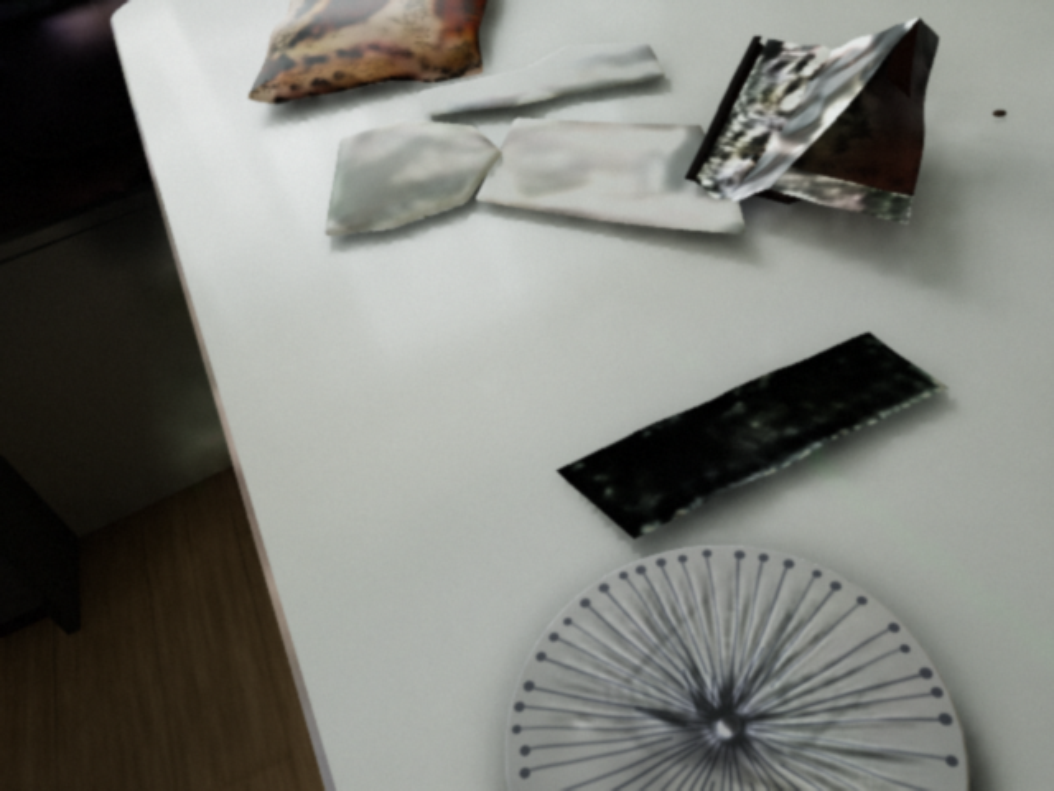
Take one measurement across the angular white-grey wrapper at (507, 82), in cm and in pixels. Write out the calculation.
Real size ~ 13.0 cm
Edges: (418, 99), (655, 54)
Apparent size = sqrt((655 - 418)**2 + (99 - 54)**2) = 241 px
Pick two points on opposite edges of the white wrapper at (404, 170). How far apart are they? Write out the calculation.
Real size ~ 8.2 cm
Edges: (331, 193), (493, 144)
Apparent size = sqrt((493 - 331)**2 + (193 - 144)**2) = 169 px
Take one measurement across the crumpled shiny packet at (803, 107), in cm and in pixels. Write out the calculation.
Real size ~ 8.4 cm
Edges: (723, 97), (923, 122)
Apparent size = sqrt((923 - 723)**2 + (122 - 97)**2) = 202 px
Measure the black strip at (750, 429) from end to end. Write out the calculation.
Real size ~ 11.0 cm
Edges: (594, 504), (902, 357)
Apparent size = sqrt((902 - 594)**2 + (504 - 357)**2) = 341 px
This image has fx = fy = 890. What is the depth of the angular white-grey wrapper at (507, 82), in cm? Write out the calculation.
Depth = focal length * real size / apparent size = 890 * 13.0 / 241 = 48.0 cm
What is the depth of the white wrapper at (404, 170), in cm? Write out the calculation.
Depth = focal length * real size / apparent size = 890 * 8.2 / 169 = 43.2 cm
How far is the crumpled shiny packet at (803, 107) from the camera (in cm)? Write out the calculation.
Depth = focal length * real size / apparent size = 890 * 8.4 / 202 = 37.0 cm
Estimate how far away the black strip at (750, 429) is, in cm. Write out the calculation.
Depth = focal length * real size / apparent size = 890 * 11.0 / 341 = 28.7 cm
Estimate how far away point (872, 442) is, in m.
0.263
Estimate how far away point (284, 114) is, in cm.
52.1
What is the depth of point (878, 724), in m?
0.197
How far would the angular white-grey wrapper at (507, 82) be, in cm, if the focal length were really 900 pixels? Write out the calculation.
Depth = focal length * real size / apparent size = 900 * 13.0 / 241 = 48.5 cm
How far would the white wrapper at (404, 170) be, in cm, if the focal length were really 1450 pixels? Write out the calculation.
Depth = focal length * real size / apparent size = 1450 * 8.2 / 169 = 70.4 cm
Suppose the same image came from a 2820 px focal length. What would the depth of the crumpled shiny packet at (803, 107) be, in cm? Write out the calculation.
Depth = focal length * real size / apparent size = 2820 * 8.4 / 202 = 117.3 cm
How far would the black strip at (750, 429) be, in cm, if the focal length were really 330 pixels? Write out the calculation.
Depth = focal length * real size / apparent size = 330 * 11.0 / 341 = 10.6 cm
